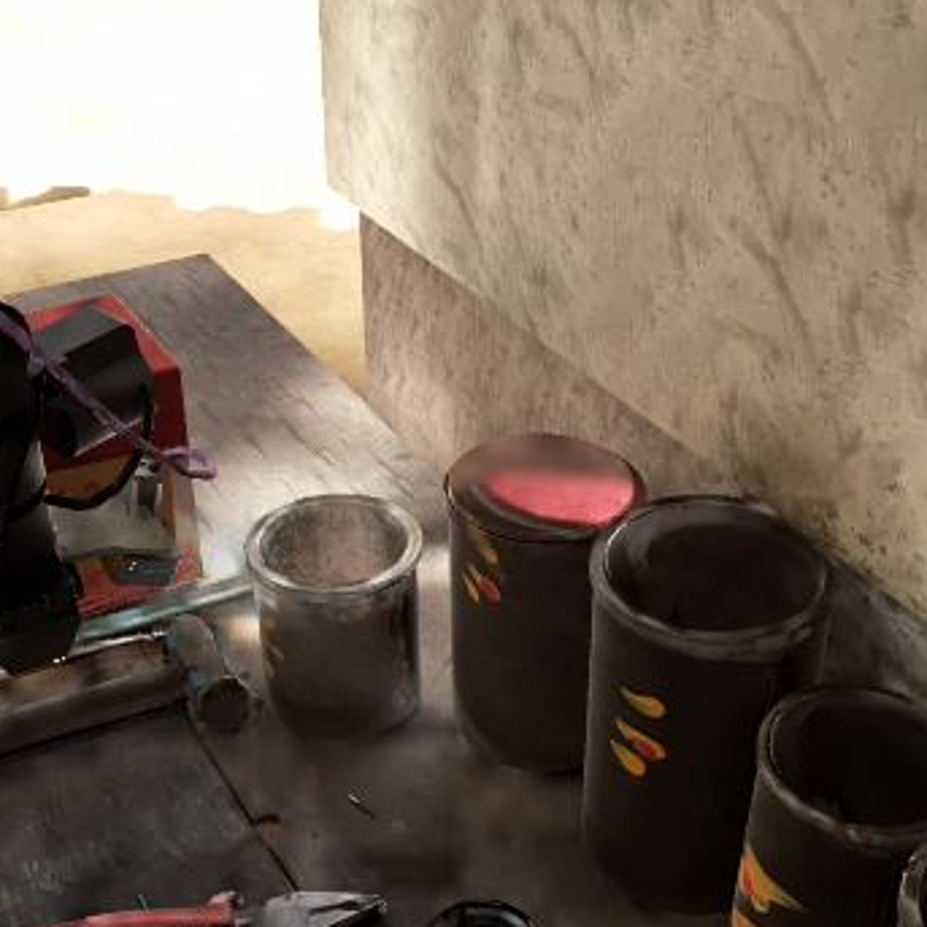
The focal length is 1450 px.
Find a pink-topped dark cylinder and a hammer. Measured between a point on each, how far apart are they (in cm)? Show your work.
Pink-topped dark cylinder: pixel (558, 479), depth ≈ 80.8 cm
Hammer: pixel (233, 701), depth ≈ 87.3 cm
Difference in the image plane ≈ 23.4 cm
Depth difference = 87.3 − 80.8 = 6.5 cm
Total distance = √(difference in the image plane² + depth difference²) = √(23.4² + 6.5²) = 24.3 cm
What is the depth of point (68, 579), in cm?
84.7
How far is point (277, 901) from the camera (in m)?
0.76
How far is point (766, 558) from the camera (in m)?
0.77
